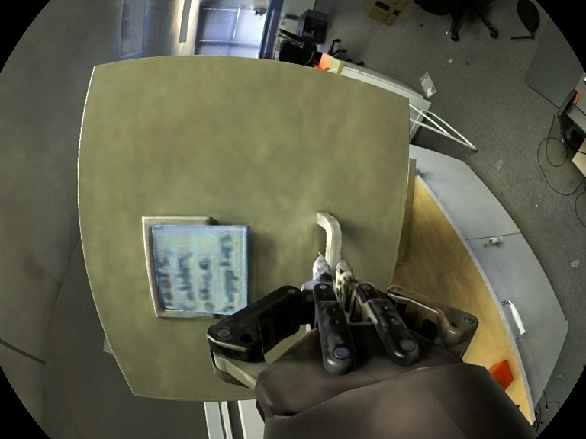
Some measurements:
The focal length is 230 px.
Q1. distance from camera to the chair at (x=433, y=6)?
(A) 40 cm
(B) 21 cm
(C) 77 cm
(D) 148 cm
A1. C

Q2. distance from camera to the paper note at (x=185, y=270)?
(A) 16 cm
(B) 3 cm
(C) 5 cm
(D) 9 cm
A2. A

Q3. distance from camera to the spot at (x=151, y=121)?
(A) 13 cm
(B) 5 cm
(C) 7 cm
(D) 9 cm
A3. A

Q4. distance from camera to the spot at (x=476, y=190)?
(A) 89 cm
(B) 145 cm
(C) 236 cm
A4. A

